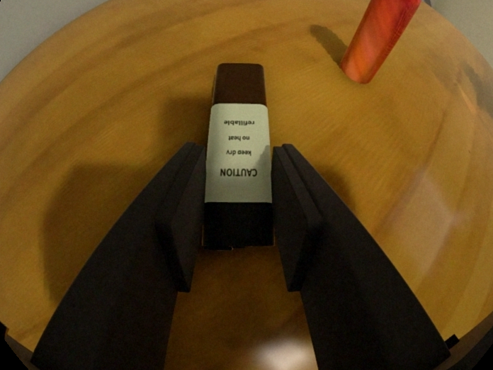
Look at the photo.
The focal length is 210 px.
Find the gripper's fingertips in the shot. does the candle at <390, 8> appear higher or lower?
higher
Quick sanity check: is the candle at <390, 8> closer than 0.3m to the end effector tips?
yes
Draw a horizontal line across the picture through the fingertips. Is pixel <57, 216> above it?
no
